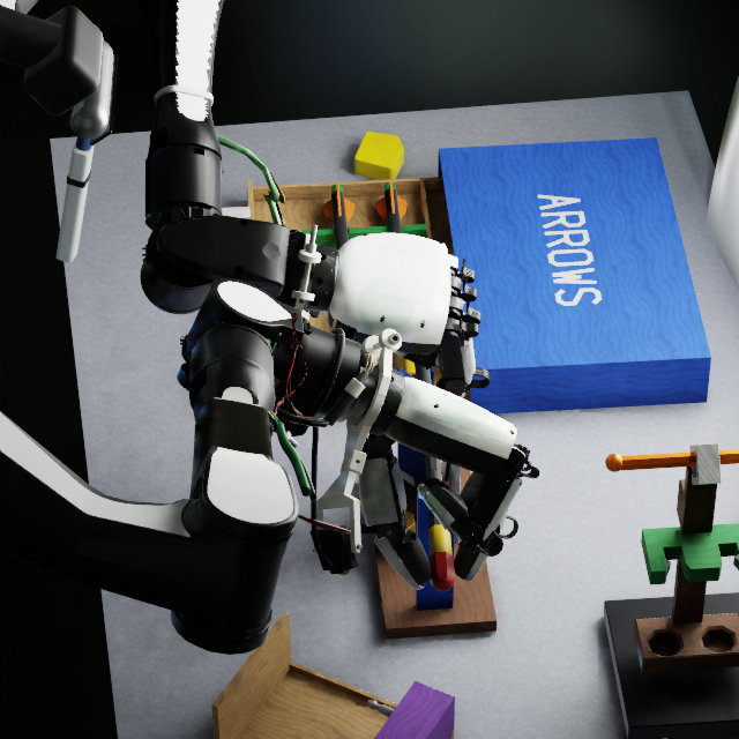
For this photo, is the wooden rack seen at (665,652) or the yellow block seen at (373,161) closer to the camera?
the wooden rack
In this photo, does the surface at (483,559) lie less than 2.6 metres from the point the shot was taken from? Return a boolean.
true
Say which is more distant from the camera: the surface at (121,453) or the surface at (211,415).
the surface at (121,453)
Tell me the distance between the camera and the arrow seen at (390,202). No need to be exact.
approx. 2.5 metres
